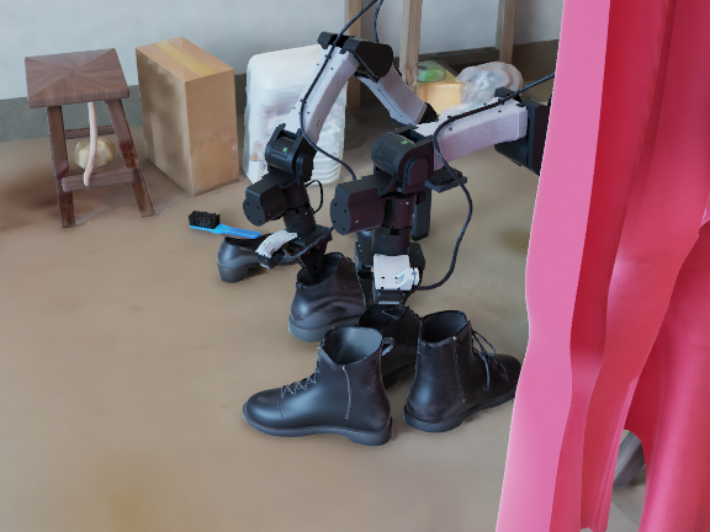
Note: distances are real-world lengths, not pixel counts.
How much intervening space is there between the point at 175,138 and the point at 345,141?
51.6 cm

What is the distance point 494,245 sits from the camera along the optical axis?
2.252 meters

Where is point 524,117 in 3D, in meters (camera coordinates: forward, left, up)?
(1.540, -0.254, 0.224)

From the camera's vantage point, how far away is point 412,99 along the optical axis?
204.1 centimetres

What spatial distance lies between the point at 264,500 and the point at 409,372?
1.348 feet

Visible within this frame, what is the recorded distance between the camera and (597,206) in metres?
1.039

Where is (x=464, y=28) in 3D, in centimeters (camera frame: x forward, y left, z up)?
(299.4, -32.1, 70.1)

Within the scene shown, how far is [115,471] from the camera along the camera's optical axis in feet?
5.265

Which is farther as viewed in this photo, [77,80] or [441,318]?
[77,80]

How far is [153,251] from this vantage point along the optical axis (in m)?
2.207

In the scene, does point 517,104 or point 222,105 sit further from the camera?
point 222,105

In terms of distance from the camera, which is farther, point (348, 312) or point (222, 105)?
point (222, 105)

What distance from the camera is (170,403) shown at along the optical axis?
175.5 centimetres

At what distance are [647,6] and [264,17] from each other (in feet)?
6.409

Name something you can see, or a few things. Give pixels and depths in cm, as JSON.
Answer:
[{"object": "brown cardboard box", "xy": [189, 108], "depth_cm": 232.3}, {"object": "small stool", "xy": [99, 72], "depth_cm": 226.1}]

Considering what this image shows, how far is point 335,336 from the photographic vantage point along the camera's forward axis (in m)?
1.662

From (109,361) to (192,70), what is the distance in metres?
0.808

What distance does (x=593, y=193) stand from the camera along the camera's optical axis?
1037 mm
